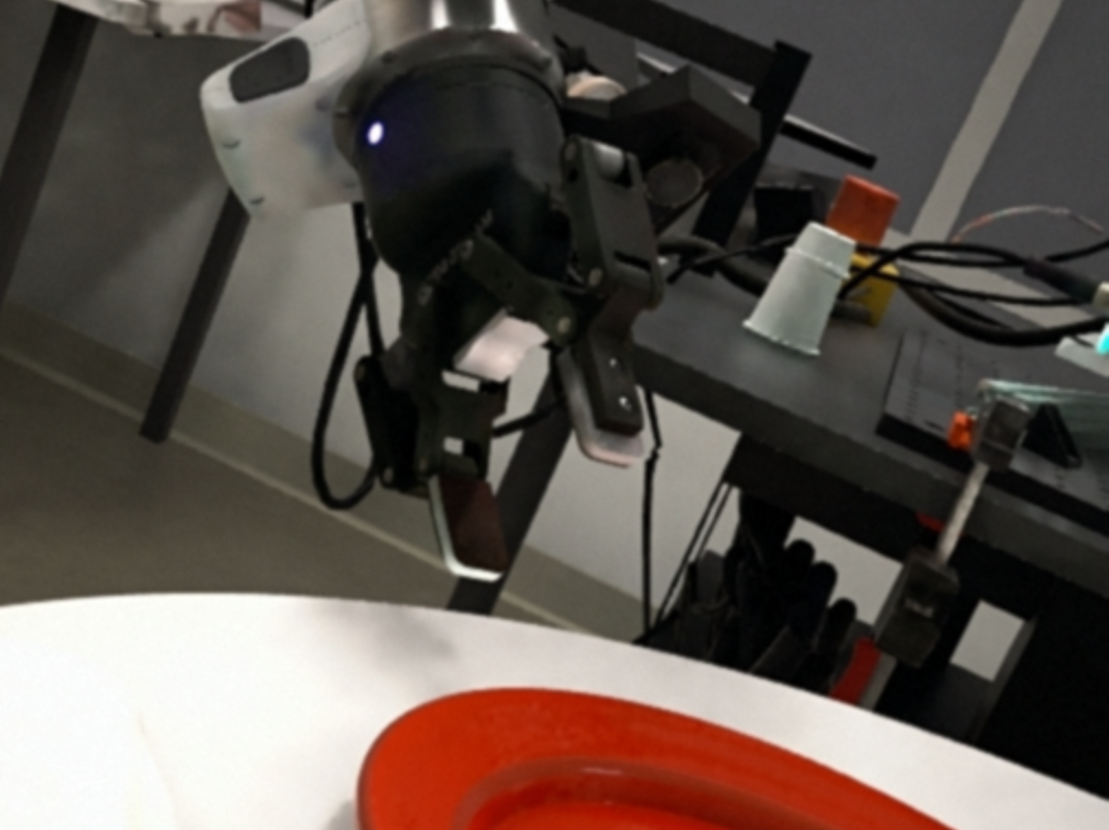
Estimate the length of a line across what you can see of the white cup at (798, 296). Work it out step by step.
Real span ≈ 5.1 cm
Edge pixels: (778, 345), (815, 258)
Span in the image = √((815 - 778)² + (345 - 258)²) = 95 px
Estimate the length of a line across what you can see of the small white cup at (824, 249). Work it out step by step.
Real span ≈ 3.1 cm
Edge pixels: (798, 236), (849, 262)
Span in the image = √((849 - 798)² + (262 - 236)²) = 57 px
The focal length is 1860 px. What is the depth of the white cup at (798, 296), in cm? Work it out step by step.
Depth = focal length · real span / span in the image = 1860 · 5.1 / 95 = 99.9 cm
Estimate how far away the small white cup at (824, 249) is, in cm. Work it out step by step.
Depth = focal length · real span / span in the image = 1860 · 3.1 / 57 = 101.2 cm
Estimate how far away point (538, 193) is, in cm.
61.0
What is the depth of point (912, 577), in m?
0.823
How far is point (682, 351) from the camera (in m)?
0.895
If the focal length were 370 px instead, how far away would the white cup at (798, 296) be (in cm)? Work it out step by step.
Depth = focal length · real span / span in the image = 370 · 5.1 / 95 = 19.9 cm
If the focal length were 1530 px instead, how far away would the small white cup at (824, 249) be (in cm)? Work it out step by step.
Depth = focal length · real span / span in the image = 1530 · 3.1 / 57 = 83.2 cm
